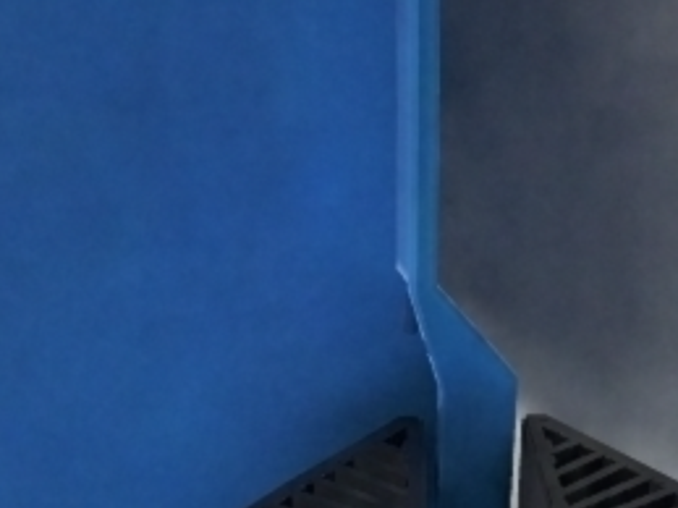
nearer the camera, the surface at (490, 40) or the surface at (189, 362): surface at (189, 362)
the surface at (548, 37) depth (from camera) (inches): 10.1
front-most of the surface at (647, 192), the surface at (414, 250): surface at (414, 250)
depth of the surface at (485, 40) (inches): 11.1
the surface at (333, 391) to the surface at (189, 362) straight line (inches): 0.7
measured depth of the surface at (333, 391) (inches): 6.6
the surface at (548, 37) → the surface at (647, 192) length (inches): 1.6
